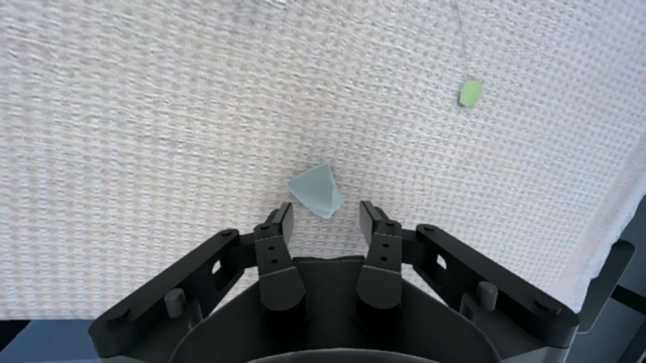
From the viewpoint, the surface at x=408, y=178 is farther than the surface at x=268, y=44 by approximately 52 mm.
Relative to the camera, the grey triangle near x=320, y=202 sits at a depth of 173 mm.
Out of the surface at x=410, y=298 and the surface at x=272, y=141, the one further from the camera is the surface at x=272, y=141.
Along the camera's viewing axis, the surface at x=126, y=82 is 149 mm out.
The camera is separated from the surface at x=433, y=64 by 186 mm.
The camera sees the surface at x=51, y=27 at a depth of 135 mm.
